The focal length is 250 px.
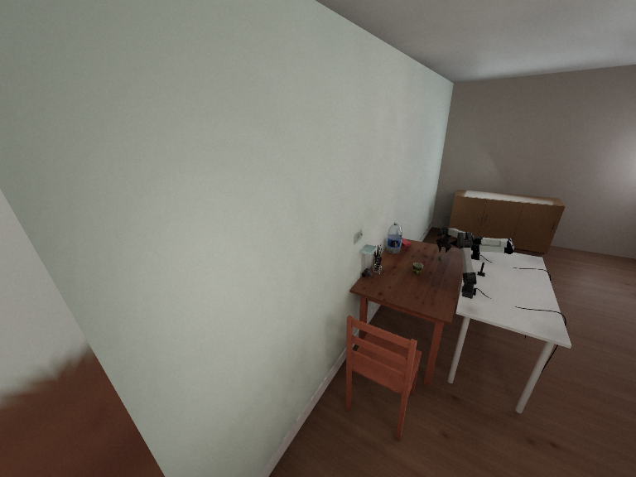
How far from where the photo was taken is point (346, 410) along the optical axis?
1925 mm

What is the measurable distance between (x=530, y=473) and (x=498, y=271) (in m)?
1.360

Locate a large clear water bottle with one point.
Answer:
(396, 235)

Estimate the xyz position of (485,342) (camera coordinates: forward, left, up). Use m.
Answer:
(2.448, -1.630, -1.010)

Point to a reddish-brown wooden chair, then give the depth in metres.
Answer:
(382, 350), 1.511 metres

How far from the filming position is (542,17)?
1.425 metres

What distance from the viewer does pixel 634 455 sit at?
1601mm

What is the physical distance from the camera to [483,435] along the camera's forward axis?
1.739 m

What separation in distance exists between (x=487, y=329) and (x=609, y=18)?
2.494 metres

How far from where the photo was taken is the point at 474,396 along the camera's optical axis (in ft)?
6.505

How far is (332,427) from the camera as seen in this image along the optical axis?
1.820 metres

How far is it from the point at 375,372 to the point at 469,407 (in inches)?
33.66

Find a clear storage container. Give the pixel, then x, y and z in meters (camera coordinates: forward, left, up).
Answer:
(368, 274), at (2.178, -0.440, -0.311)

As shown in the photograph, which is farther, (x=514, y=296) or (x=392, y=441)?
(x=514, y=296)

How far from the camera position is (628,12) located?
140.9 centimetres

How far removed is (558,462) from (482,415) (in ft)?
1.380

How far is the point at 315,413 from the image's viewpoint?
191.3 cm

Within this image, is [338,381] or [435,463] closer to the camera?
[435,463]

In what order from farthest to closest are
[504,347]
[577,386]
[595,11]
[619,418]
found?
1. [504,347]
2. [577,386]
3. [619,418]
4. [595,11]

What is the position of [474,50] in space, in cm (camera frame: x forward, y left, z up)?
(206.1, -128.4, 154.1)
